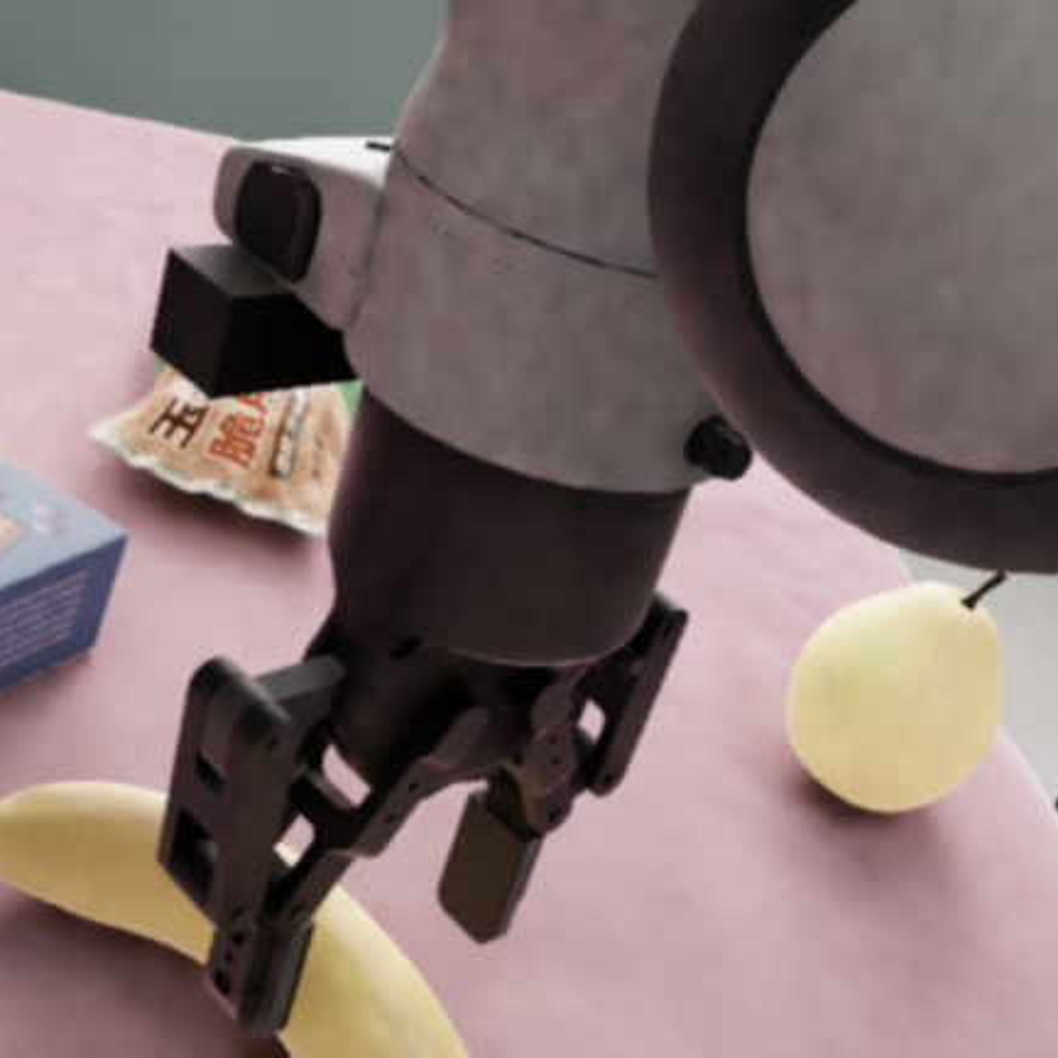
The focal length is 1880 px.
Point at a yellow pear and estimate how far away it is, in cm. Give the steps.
Pixel: (929, 721)
Edges: (890, 810), (898, 590)
Apparent size = √((898 − 890)² + (810 − 590)²) = 220 px
Actual size ≈ 7.5 cm
Depth = focal length × actual size ÷ apparent size = 1880 × 7.5 ÷ 220 = 64.1 cm
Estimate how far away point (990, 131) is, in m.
0.221
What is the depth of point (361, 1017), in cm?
45.5
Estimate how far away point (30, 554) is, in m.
0.565
